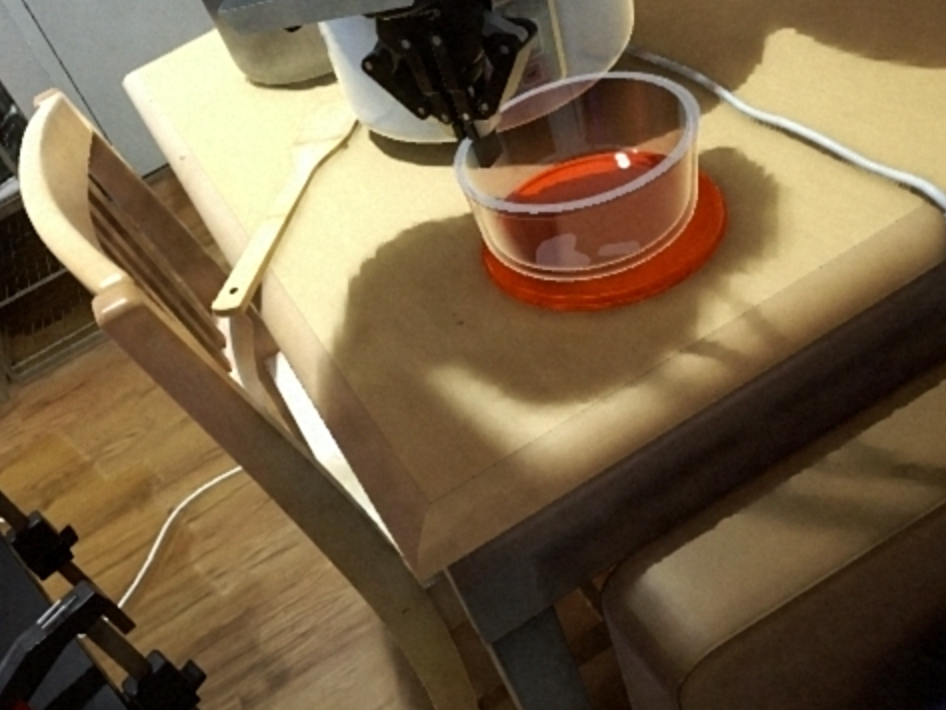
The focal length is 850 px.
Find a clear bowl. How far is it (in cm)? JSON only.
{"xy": [585, 189], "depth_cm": 58.8}
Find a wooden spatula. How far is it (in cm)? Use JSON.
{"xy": [325, 139], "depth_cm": 79.0}
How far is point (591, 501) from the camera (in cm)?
50.3
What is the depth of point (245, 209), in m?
0.76
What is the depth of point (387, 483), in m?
0.48
